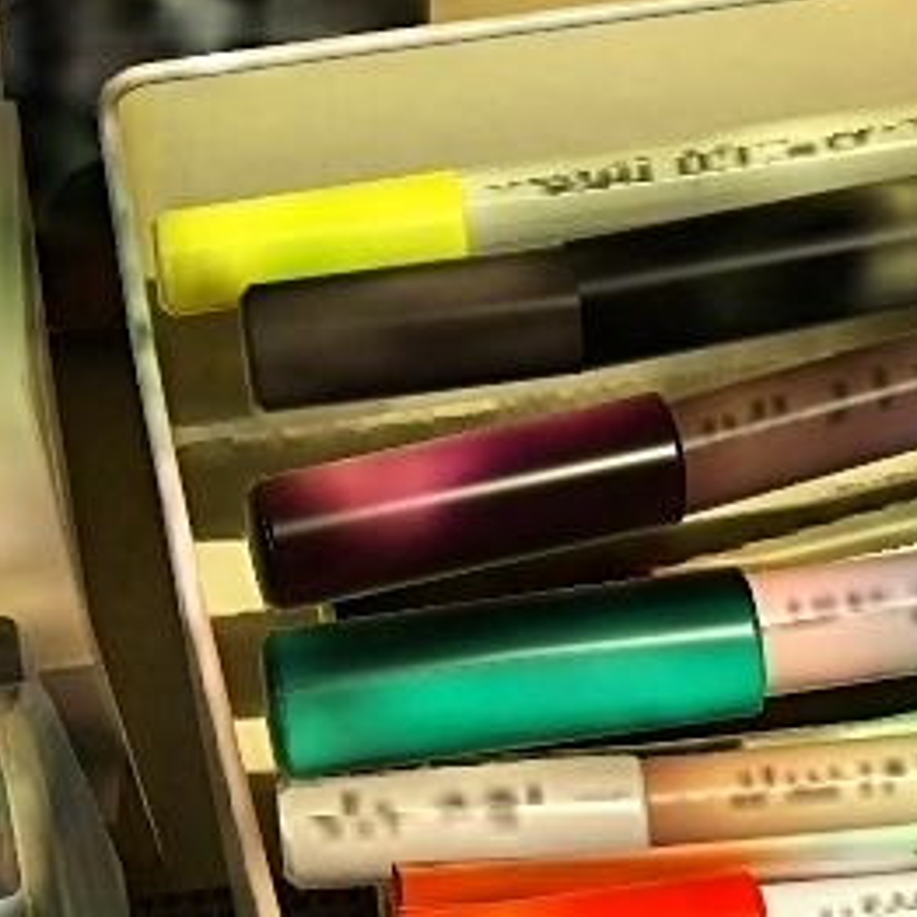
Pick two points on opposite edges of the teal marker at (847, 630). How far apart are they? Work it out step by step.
Real size ≈ 1.4 cm
Endpoints: (838, 560), (854, 682)
Size in pixels = √((854 − 838)² + (682 − 560)²) = 123 px
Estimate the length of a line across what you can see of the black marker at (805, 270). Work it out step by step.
Real size ≈ 1.6 cm
Endpoints: (792, 196), (815, 328)
Size in pixels = √((815 − 792)² + (328 − 196)²) = 134 px
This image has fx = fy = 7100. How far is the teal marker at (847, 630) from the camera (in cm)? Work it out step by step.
Depth = focal length × real size ÷ size in pixels = 7100 × 1.4 ÷ 123 = 80.8 cm
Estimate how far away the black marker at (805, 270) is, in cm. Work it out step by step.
Depth = focal length × real size ÷ size in pixels = 7100 × 1.6 ÷ 134 = 84.8 cm
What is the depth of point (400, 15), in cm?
89.2
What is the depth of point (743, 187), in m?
0.85
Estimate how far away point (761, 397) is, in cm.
82.9
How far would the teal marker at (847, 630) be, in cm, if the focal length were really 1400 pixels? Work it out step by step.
Depth = focal length × real size ÷ size in pixels = 1400 × 1.4 ÷ 123 = 15.9 cm
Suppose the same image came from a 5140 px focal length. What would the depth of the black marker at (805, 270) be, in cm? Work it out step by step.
Depth = focal length × real size ÷ size in pixels = 5140 × 1.6 ÷ 134 = 61.4 cm
